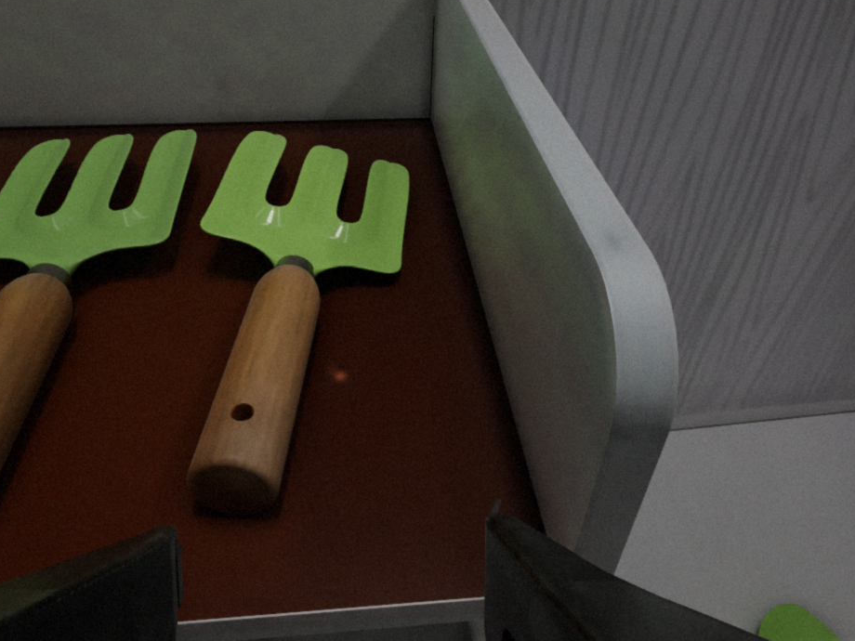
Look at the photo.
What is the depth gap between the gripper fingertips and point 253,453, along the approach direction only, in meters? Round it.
about 0.05 meters
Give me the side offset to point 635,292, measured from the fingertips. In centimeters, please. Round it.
5 centimeters to the right
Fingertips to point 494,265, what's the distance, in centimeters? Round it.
about 12 centimeters
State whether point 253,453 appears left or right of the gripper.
left
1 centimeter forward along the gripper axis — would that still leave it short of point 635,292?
yes
